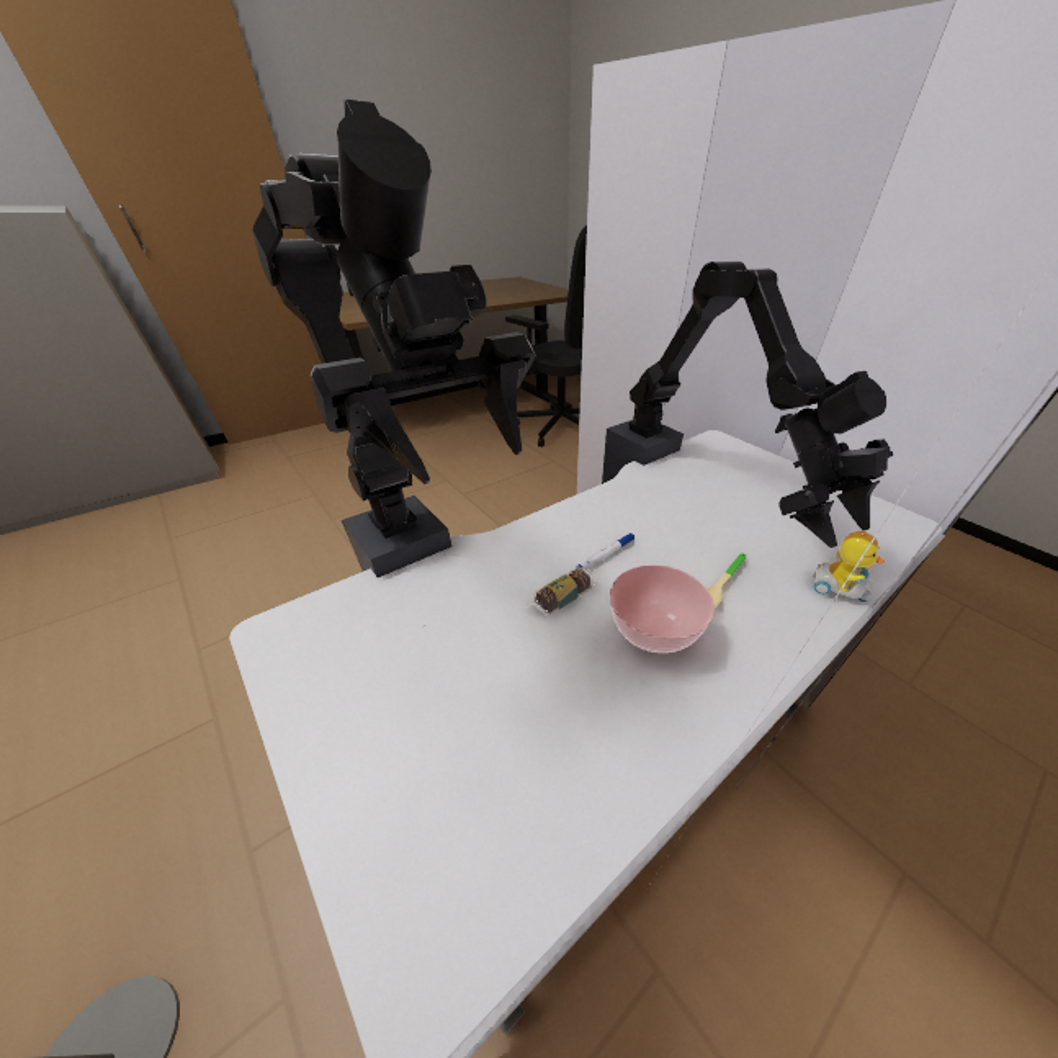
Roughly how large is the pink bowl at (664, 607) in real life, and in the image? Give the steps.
True size ≈ 14.7 cm
Edge pixels: (611, 608), (714, 608)
Size in the image = 714 - 611 = 103 px
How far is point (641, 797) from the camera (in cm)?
47.6
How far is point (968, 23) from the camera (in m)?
0.625
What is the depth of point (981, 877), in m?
1.067
